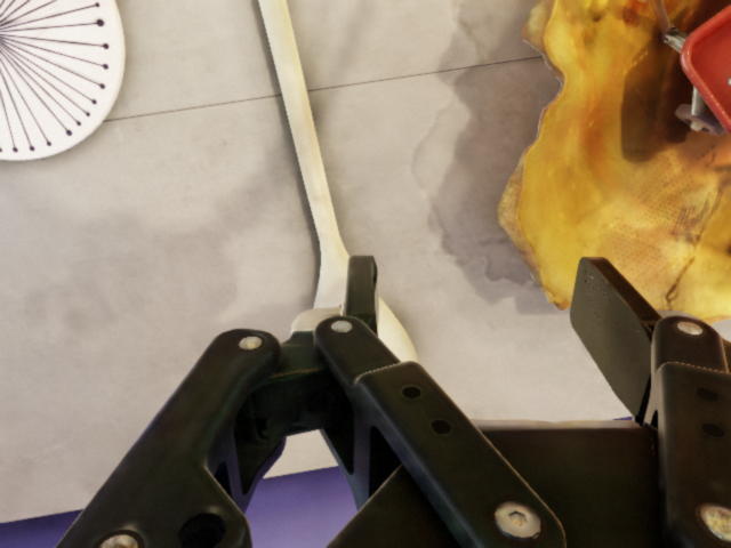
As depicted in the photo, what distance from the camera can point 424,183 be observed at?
280 mm

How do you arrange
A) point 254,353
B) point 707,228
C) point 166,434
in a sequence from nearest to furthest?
point 166,434, point 254,353, point 707,228

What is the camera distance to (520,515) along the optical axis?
0.071 metres

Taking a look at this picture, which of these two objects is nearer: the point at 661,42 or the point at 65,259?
the point at 661,42

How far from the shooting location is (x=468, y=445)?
0.082m

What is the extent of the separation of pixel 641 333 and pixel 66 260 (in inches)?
10.18

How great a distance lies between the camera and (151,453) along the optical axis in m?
0.086

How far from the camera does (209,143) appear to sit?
0.859 feet

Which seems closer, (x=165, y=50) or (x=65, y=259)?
(x=165, y=50)

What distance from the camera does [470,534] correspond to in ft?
0.230

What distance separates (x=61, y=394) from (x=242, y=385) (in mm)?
259

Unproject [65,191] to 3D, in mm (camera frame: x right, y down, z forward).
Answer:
(-139, -38, 265)

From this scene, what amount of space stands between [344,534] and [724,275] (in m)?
0.266

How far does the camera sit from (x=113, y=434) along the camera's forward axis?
0.327 meters

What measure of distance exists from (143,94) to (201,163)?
0.125ft

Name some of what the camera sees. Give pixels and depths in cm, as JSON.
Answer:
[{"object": "wooden spoon", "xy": [331, 258], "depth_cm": 28.0}]

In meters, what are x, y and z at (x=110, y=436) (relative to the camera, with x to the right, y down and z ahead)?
(-0.147, 0.093, 0.327)

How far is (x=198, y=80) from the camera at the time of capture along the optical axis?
25.0 cm
